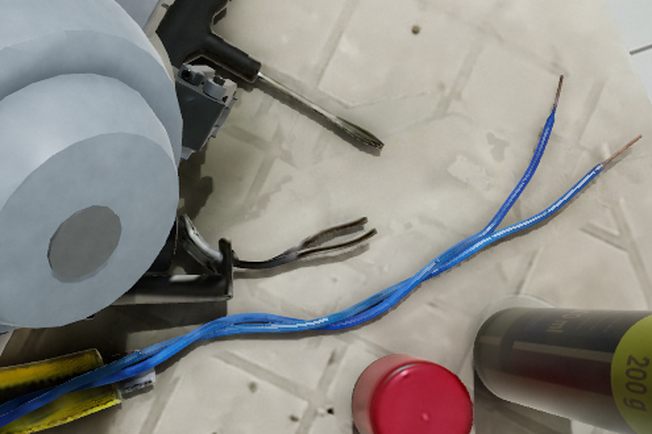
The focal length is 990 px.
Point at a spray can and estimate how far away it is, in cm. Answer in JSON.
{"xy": [584, 353], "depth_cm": 41.3}
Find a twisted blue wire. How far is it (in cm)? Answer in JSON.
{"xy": [544, 137], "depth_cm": 56.3}
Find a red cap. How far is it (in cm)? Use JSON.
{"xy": [412, 412], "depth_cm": 50.7}
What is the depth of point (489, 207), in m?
0.568
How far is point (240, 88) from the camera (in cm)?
56.6
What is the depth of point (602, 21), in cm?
58.8
